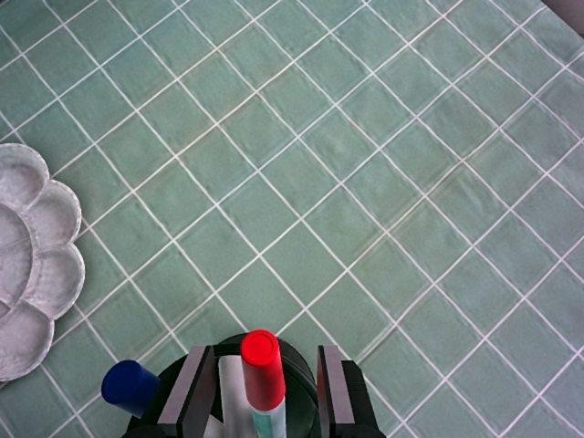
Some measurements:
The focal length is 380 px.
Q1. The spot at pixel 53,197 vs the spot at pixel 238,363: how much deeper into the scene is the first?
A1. approximately 4.1 cm

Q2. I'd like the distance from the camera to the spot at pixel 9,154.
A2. approximately 27.0 cm

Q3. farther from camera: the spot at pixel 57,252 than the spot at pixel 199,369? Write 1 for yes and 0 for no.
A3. 1

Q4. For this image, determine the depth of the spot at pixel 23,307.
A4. approximately 25.6 cm

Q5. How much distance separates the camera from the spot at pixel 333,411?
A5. approximately 10.3 cm

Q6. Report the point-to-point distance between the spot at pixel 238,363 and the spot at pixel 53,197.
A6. approximately 17.7 cm

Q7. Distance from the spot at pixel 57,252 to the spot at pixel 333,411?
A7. approximately 23.6 cm

